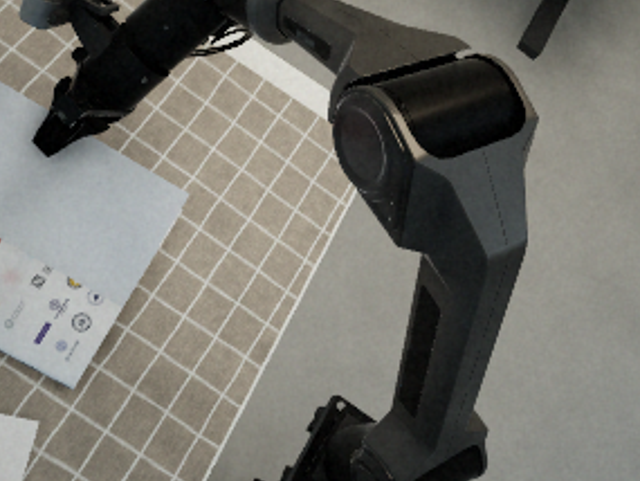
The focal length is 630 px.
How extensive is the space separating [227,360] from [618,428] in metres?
1.466

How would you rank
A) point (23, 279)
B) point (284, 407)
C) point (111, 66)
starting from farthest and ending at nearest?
point (284, 407), point (23, 279), point (111, 66)

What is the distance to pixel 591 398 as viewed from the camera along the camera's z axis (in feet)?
5.693

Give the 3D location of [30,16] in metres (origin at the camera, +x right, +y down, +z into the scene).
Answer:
(-0.225, -0.174, 0.472)

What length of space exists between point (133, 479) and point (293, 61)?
1341 mm

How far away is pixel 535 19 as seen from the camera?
2060mm

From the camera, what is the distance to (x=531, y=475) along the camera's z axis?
1.595 metres

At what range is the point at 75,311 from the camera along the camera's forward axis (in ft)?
1.892

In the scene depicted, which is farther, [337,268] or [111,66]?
[337,268]

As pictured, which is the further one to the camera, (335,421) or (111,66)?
(335,421)

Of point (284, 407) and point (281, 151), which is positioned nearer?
point (281, 151)

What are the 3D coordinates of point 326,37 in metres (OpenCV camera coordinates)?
(0.003, -0.123, 0.383)

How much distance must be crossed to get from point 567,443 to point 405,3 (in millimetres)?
1320

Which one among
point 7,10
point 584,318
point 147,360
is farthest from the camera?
point 584,318

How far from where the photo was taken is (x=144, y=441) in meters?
0.583

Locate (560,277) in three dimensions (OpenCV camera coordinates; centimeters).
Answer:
(67.1, 10.5, 182.2)

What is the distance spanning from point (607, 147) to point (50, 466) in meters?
1.956

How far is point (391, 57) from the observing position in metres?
0.353

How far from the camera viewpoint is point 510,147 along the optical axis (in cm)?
34.4

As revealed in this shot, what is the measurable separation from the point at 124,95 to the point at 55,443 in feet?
1.048

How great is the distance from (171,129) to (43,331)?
0.260 m

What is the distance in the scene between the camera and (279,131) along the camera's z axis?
742mm

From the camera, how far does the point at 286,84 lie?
0.766 metres
